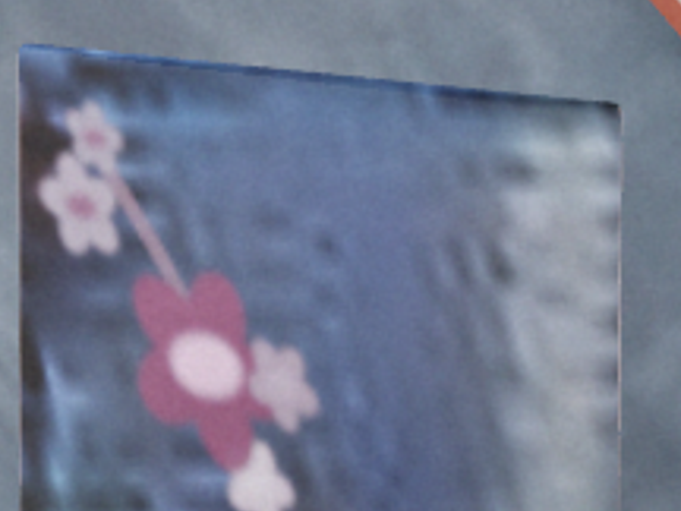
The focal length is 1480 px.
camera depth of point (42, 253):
13 centimeters.
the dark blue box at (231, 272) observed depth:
13 centimeters.
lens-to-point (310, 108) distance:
13 centimeters.
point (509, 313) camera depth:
13 centimeters.
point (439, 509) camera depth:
13 centimeters.
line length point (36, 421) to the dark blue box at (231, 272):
2 centimeters.
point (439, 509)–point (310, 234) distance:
3 centimeters.
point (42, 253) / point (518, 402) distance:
4 centimeters.
